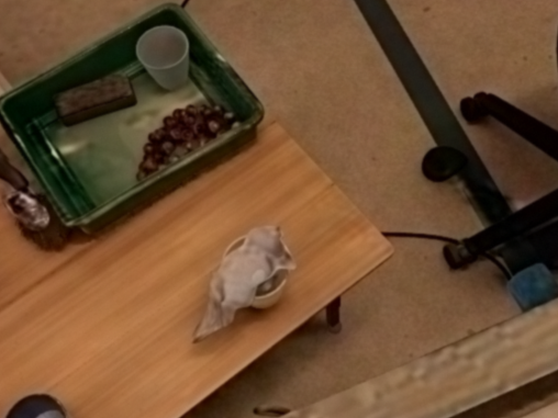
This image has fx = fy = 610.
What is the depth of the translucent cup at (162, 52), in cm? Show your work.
Physical size ≈ 9.4 cm
Endpoints: (162, 26), (162, 86)
Size in the image = 86 - 26 = 60 px
Distance from the camera = focal length · physical size / size in the image = 610 · 9.4 / 60 = 95.6 cm
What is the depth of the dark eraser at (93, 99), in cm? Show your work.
Physical size ≈ 13.0 cm
Endpoints: (56, 112), (132, 87)
Size in the image = √((132 - 56)² + (112 - 87)²) = 80 px
Distance from the camera = focal length · physical size / size in the image = 610 · 13.0 / 80 = 99.1 cm
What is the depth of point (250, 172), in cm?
97.8
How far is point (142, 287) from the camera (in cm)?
91.9
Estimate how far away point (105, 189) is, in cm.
97.3
